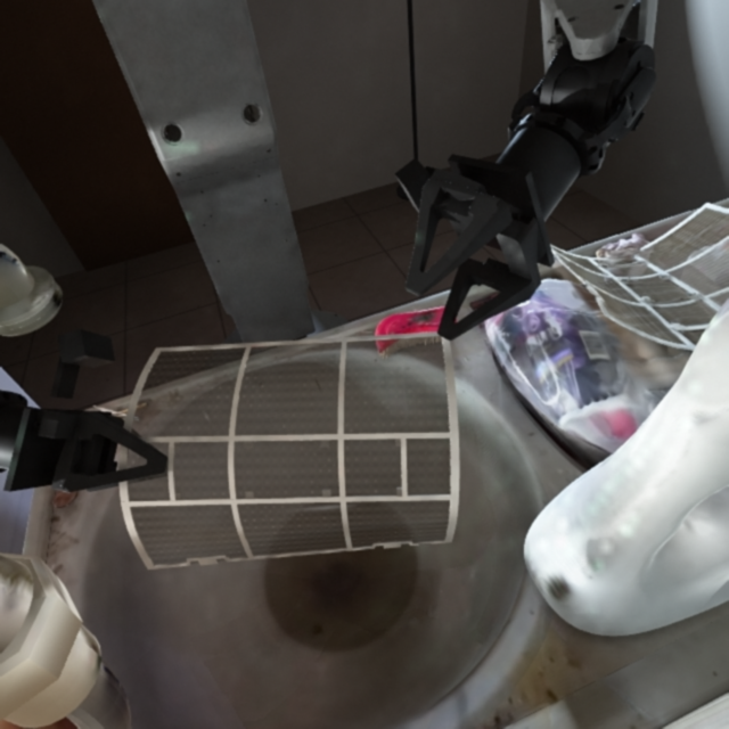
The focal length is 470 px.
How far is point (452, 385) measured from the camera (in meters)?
0.409

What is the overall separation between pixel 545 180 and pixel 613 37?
108 millimetres

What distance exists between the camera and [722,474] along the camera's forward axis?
9.01 inches

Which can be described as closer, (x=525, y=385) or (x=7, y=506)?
(x=525, y=385)

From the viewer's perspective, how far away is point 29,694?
0.096 m

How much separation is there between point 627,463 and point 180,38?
2.368 ft

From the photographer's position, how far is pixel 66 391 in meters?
0.431

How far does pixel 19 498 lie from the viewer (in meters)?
0.746

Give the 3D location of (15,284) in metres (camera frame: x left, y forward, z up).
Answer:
(0.103, 0.140, 0.024)

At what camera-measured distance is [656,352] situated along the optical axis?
1.526 feet

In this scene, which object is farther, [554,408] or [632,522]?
[554,408]

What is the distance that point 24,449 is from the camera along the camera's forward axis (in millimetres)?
377

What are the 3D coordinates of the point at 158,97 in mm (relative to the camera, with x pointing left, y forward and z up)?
(286, 661, 372)

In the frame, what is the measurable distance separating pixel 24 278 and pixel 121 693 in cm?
12.8

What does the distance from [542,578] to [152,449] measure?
333mm

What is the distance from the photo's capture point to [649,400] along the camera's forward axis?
0.444 meters

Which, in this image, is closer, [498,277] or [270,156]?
[498,277]

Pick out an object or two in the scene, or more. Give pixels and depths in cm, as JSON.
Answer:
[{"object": "filter", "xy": [240, 449], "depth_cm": 40.9}]
